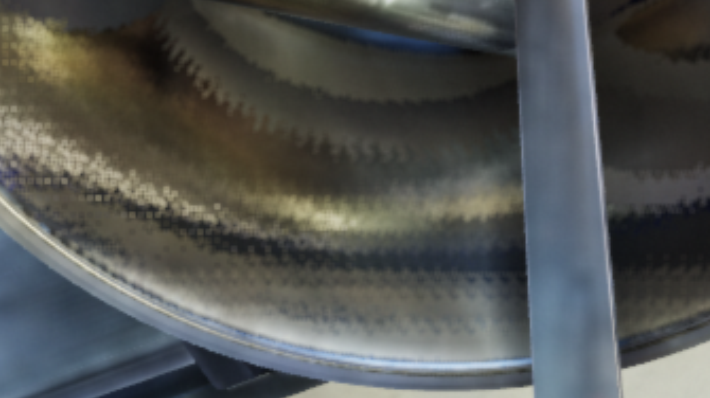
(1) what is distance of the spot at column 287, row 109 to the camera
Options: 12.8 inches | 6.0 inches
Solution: 12.8 inches
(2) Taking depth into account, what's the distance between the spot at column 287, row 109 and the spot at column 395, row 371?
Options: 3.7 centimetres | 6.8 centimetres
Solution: 6.8 centimetres
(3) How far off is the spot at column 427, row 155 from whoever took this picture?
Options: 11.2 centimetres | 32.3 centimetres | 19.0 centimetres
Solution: 32.3 centimetres
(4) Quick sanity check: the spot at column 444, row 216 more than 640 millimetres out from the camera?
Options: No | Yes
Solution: No
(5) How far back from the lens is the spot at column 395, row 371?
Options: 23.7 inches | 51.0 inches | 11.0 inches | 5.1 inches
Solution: 11.0 inches
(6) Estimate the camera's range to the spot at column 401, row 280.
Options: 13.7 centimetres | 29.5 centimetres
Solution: 29.5 centimetres
